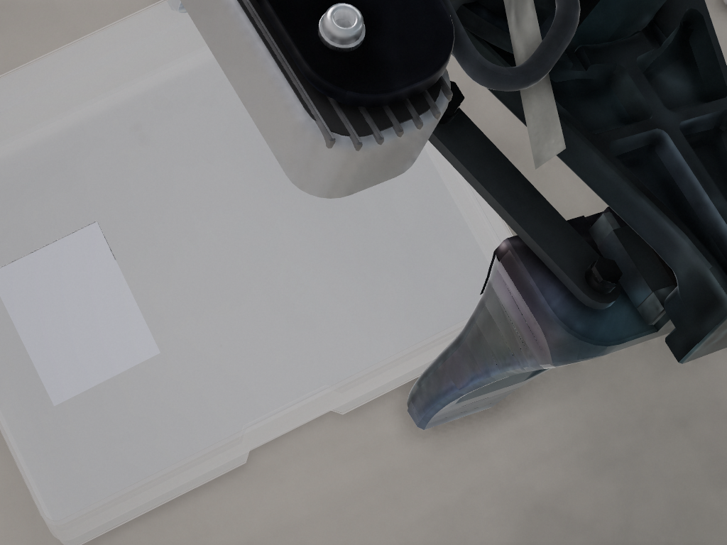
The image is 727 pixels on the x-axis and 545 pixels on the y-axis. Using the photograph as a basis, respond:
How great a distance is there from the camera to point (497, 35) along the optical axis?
395mm

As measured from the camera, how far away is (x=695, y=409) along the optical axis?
497mm

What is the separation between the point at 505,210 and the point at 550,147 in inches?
1.50

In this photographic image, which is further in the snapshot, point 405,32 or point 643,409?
point 643,409

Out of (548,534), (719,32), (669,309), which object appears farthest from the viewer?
(719,32)

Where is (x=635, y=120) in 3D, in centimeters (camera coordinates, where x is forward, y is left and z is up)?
(40.9, -4.7, 2.6)

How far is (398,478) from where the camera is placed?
0.493m

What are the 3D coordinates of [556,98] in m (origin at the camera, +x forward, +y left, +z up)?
(0.406, -0.033, 0.030)

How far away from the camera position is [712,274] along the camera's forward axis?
393 mm

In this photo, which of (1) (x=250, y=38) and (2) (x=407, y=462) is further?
(2) (x=407, y=462)

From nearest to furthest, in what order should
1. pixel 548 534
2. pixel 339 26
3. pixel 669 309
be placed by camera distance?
pixel 339 26, pixel 669 309, pixel 548 534

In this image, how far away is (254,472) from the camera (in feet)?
1.620

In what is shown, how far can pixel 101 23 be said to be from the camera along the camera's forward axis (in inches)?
20.68

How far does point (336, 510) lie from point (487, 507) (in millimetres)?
31

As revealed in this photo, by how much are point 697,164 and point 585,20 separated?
1.22 inches

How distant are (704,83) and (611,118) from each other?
2.4 centimetres

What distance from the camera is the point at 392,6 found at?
0.340m

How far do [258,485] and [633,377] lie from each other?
82mm

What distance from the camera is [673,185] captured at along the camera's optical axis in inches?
15.95

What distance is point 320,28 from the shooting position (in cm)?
33.6

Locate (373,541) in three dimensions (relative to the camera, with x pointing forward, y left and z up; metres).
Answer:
(0.489, -0.002, -0.055)

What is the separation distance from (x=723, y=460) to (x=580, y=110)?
4.58 inches

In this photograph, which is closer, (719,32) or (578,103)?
(578,103)
